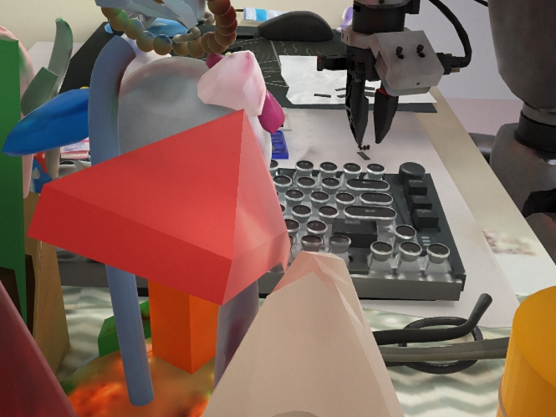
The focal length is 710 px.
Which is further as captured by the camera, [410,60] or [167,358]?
[410,60]

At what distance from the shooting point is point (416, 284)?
1.615 ft

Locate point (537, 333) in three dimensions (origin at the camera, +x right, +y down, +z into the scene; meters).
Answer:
(0.108, 0.052, 0.298)

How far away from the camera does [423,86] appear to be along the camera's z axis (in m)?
0.622

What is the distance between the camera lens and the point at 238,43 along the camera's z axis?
3.602 ft

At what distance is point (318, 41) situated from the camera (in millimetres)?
1140

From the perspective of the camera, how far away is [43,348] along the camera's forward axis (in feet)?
1.323

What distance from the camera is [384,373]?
0.817ft

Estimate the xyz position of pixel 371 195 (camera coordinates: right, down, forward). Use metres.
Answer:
(0.073, -0.010, 0.556)

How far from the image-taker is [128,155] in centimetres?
21.5

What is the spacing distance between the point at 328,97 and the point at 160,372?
561mm

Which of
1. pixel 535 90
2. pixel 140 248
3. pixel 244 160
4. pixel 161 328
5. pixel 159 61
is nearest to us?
pixel 140 248

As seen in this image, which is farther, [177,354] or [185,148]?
[177,354]

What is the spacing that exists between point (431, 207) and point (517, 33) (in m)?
0.301

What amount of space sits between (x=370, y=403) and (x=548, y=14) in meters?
0.580

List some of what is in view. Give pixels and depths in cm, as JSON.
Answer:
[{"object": "black computer mouse", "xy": [282, 22], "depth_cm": 113.2}, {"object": "black glasses", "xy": [464, 353], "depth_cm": 42.3}, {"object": "red angular wedge", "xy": [157, 227], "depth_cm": 19.5}]

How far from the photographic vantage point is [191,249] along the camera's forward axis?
0.655 ft

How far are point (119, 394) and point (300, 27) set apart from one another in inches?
33.45
